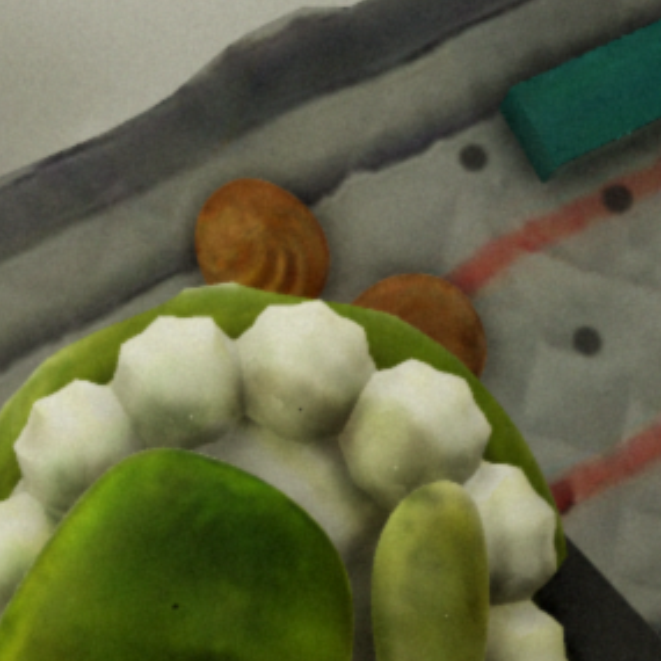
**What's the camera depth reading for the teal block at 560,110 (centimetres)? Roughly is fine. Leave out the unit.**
35

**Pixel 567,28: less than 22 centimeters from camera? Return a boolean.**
false

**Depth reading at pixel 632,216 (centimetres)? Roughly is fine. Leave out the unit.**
36

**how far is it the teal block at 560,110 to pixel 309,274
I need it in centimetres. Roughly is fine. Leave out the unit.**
9

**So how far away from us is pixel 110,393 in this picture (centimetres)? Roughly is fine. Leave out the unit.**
11

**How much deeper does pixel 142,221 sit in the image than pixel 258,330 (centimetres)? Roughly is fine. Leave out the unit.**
23

